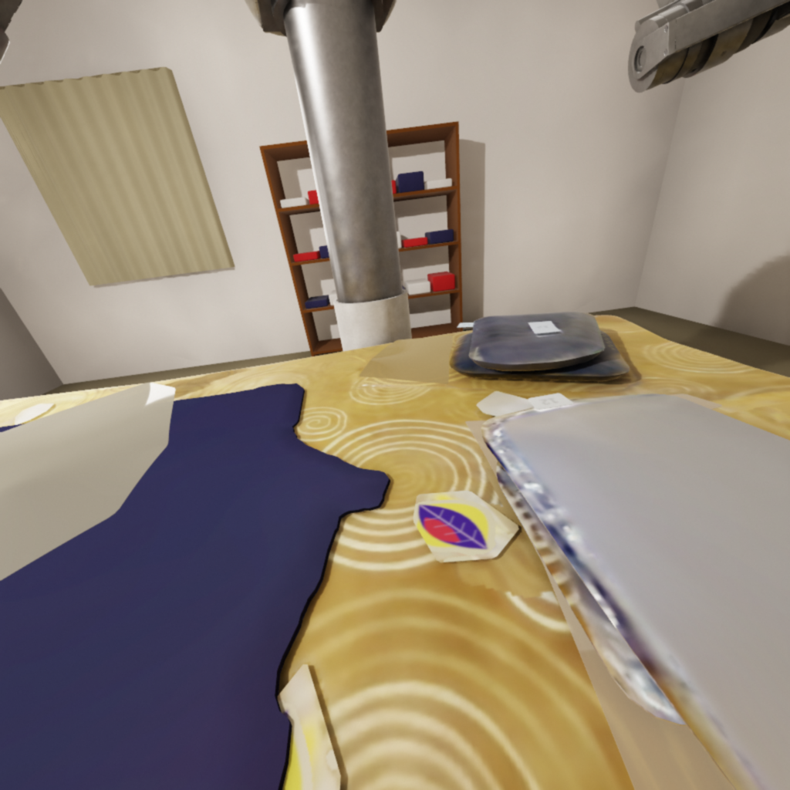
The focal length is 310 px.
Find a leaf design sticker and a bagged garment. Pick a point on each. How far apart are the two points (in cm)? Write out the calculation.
Leaf design sticker: at (460, 519), depth ≈ 22.1 cm
Bagged garment: at (565, 339), depth ≈ 38.9 cm
Difference across the image ≈ 22.6 cm
Depth difference = 38.9 − 22.1 = 16.8 cm
Distance = √(difference across the image² + depth difference²) = √(22.6² + 16.8²) = 28.2 cm
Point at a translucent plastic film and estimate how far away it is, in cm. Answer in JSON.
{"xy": [416, 367], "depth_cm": 45.8}
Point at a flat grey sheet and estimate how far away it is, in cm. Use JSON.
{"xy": [57, 460], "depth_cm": 29.1}
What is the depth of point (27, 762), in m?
0.131
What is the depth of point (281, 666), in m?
0.155
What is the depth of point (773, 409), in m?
0.293
